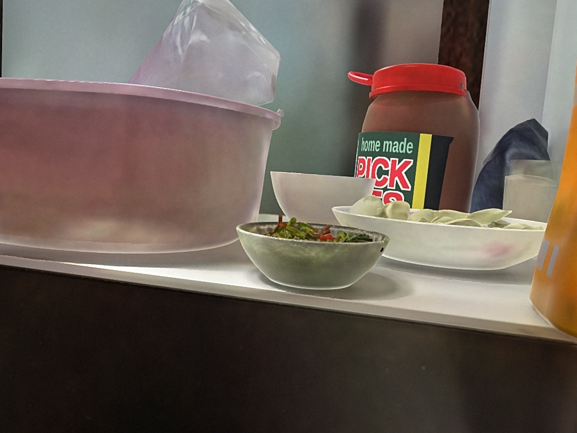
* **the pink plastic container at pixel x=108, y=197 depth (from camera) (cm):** 31.2
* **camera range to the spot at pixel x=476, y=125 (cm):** 61.6
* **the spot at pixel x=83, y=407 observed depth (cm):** 28.4
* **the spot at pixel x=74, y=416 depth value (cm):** 28.6
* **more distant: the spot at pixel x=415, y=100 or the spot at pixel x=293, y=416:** spot at pixel x=415, y=100
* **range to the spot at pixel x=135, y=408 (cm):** 27.6
